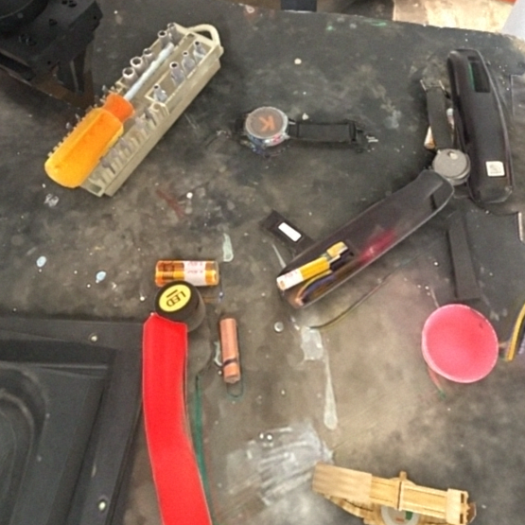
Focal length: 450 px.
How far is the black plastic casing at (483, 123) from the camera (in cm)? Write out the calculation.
Physical size ≈ 4.5 cm
Edge pixels: (457, 129), (504, 120)
Size in pixels = √((504 - 457)² + (129 - 120)²) = 48 px
Distance from the camera = focal length × physical size / size in pixels = 450 × 4.5 / 48 = 42.2 cm
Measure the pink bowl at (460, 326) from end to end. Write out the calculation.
Physical size ≈ 5.7 cm
Edge pixels: (424, 325), (495, 361)
Size in pixels = √((495 - 424)² + (361 - 325)²) = 80 px
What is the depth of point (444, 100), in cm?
46.2
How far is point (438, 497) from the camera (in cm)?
30.2
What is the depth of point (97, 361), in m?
0.35
